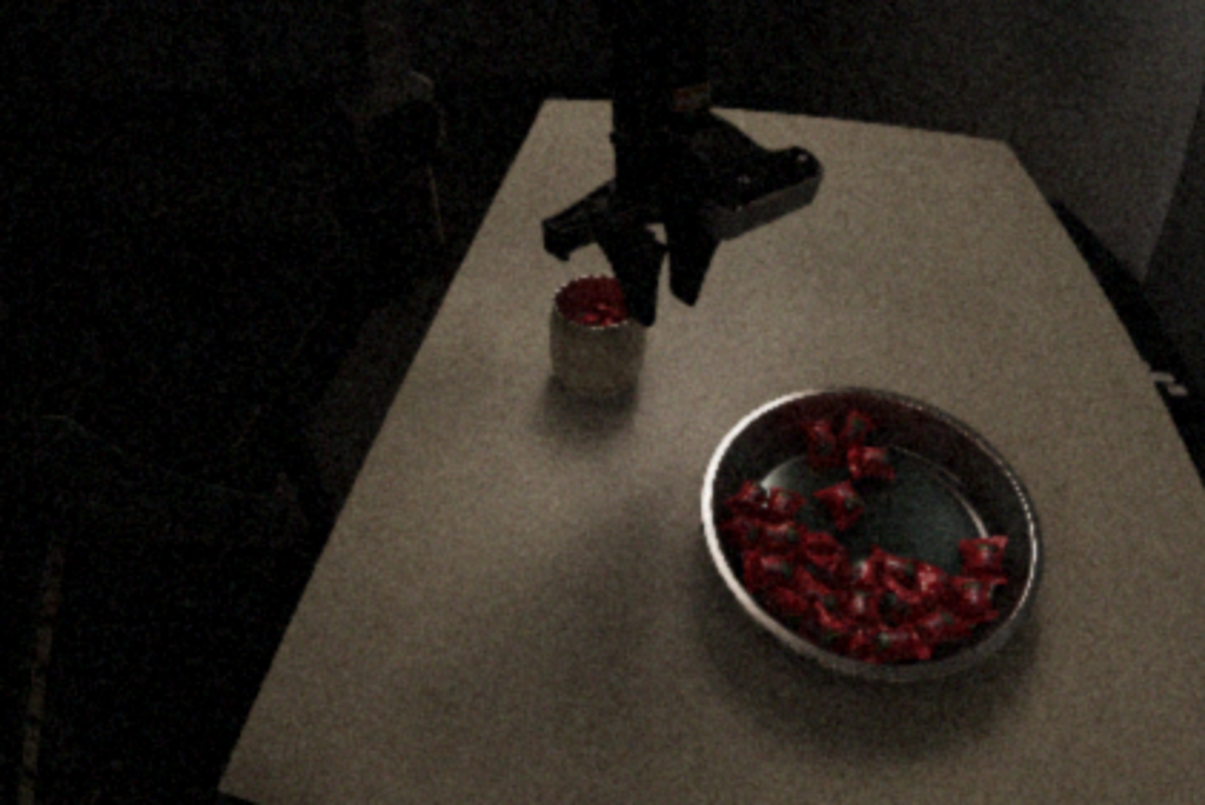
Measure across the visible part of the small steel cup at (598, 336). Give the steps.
Real size ~ 9.4 cm
Opposite edges: (598, 275), (598, 397)
Size in pixels = 397 - 275 = 122 px
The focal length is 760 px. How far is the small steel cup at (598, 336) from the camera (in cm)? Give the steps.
Distance = focal length * real size / size in pixels = 760 * 9.4 / 122 = 58.6 cm
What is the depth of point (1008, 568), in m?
0.410
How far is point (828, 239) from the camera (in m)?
0.740
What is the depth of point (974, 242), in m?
0.726
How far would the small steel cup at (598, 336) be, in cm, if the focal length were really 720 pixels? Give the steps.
Distance = focal length * real size / size in pixels = 720 * 9.4 / 122 = 55.5 cm
